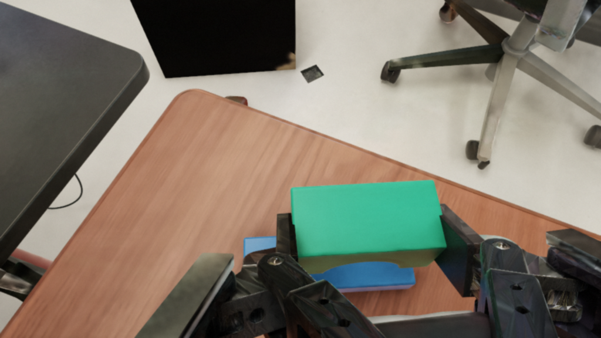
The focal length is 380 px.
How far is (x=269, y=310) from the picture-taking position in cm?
11.6

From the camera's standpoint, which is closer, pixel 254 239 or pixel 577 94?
pixel 254 239

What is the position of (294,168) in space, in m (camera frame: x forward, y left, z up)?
(0.247, 0.004, 0.001)

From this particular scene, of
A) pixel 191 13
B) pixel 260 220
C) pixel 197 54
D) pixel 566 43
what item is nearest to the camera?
pixel 260 220

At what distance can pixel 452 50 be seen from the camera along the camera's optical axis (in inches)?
43.89

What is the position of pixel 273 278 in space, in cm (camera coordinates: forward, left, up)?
(10.9, 0.8, -3.1)

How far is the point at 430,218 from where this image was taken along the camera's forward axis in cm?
15.1

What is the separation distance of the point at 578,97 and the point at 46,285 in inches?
49.84

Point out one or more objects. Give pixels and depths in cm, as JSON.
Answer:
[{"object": "grey chair", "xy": [557, 24], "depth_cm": 72.5}]

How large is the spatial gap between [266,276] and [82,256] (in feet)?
0.52

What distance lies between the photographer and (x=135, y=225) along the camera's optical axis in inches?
8.97

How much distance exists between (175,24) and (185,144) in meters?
0.92

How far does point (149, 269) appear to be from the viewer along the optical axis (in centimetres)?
21.6

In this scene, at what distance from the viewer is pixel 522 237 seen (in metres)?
0.23

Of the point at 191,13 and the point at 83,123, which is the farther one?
the point at 191,13

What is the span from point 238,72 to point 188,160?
1.04 metres

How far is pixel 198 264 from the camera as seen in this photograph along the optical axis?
0.366 feet

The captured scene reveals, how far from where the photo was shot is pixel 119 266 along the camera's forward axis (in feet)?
0.71
